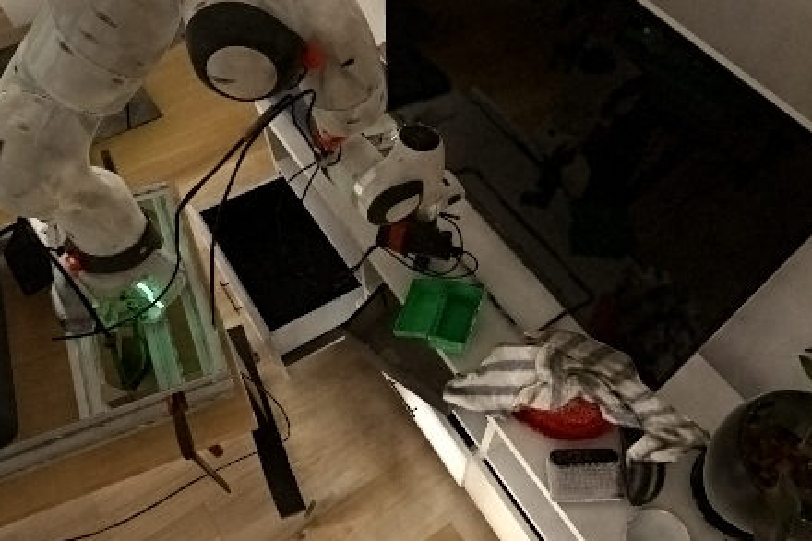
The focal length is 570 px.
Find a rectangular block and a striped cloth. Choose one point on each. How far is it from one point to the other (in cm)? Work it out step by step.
Rectangular block: pixel (565, 482), depth: about 102.9 cm
Striped cloth: pixel (668, 436), depth: about 101.6 cm
Gap in the image plane: about 20.1 cm
Depth gap = 102.9 - 101.6 = 1.3 cm
Straight-line distance = sqrt(gap in the image plane^2 + depth gap^2) = sqrt(20.1^2 + 1.3^2) = 20.1 cm
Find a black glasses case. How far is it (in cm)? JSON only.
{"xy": [639, 479], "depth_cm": 99.8}
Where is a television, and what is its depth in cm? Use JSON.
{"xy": [608, 144], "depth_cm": 86.7}
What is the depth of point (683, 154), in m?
0.762
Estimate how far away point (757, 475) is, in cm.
84.7
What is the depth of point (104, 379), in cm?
98.2
